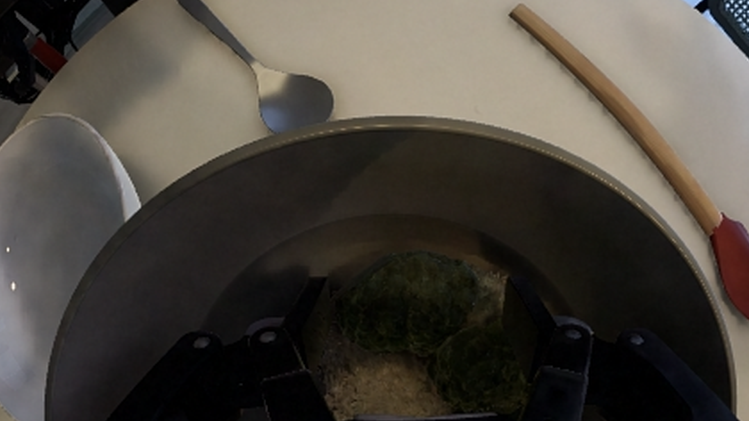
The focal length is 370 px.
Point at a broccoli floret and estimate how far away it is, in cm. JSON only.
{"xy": [411, 289], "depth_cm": 13.7}
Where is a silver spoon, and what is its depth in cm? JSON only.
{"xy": [304, 102], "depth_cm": 19.4}
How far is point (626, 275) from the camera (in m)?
0.101
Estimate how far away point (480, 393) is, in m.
0.127
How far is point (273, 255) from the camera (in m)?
0.149
